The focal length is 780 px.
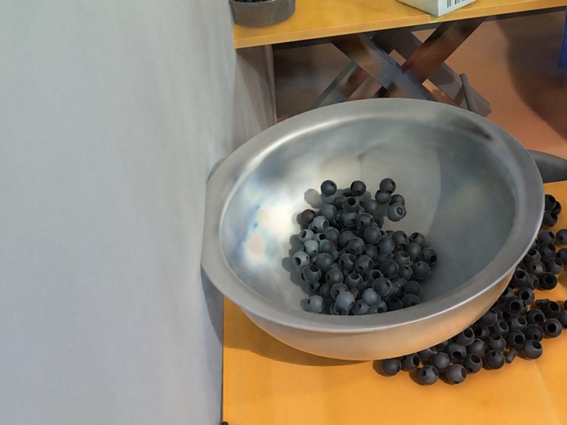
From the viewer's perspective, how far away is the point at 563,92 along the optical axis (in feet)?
6.262

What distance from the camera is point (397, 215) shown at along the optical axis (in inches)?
31.81

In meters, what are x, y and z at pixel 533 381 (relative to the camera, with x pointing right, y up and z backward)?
(0.225, -0.152, -0.702)

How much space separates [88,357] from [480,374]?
0.448 meters

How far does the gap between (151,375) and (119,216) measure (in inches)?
4.14

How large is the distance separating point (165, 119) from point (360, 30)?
712 mm

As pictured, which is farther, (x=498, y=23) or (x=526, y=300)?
(x=498, y=23)

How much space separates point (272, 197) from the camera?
2.835ft

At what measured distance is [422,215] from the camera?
0.855 meters

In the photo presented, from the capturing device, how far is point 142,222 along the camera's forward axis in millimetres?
503

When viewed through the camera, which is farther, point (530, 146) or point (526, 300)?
point (530, 146)

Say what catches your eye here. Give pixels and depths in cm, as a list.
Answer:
- bead [493, 361]: 70.6 cm
- tub [251, 11]: 125.5 cm

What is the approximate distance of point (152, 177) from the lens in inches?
21.61

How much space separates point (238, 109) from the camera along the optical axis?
47.56 inches

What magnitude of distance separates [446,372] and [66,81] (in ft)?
1.560

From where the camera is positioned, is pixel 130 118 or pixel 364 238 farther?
pixel 364 238

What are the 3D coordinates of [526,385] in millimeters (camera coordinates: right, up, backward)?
(218, -156, -699)

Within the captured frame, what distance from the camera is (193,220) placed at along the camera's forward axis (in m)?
0.695
